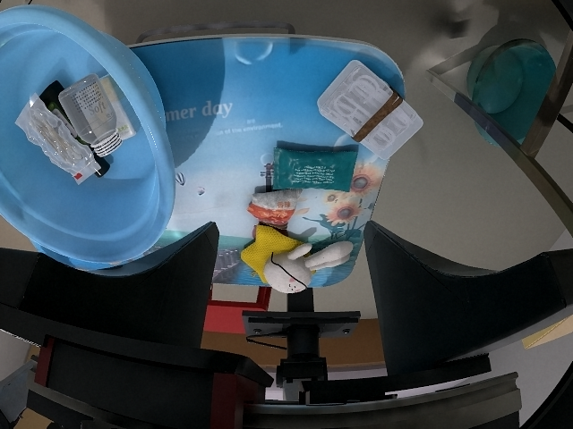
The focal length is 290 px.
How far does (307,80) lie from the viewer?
235mm

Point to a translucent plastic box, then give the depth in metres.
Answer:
(350, 86), 0.213 metres

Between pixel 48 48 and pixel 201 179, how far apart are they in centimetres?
22.5

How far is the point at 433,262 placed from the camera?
0.084m

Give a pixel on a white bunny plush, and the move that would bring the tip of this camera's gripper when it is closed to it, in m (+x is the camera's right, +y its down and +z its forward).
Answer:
[274,256], offset (-0.018, 0.054, 0.232)

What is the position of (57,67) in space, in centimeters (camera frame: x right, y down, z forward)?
(-23.2, -15.0, 20.1)

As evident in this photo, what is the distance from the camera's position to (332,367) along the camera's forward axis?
60.94 inches

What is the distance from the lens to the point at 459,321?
6.0 cm

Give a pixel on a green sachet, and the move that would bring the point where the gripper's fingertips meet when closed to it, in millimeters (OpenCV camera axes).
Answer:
(313,168), offset (25, -47, 136)

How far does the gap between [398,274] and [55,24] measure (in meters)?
0.221

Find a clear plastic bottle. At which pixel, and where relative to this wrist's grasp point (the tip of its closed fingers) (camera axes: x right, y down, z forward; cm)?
(78, 100), offset (-17.1, -9.5, 3.4)

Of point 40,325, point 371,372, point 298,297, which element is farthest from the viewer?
point 371,372

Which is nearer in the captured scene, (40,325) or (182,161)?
(40,325)

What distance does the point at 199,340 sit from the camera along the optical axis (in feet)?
0.394

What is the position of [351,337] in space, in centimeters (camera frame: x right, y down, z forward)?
(39.8, 75.5, 163.3)

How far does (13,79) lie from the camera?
0.578 feet

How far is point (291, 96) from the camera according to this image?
0.804ft

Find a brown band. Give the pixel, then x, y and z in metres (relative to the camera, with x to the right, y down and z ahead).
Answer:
[371,123], at (0.073, -0.079, 0.234)

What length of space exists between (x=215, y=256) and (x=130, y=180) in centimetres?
21.3

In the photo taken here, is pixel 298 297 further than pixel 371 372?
No

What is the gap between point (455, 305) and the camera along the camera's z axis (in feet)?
0.207
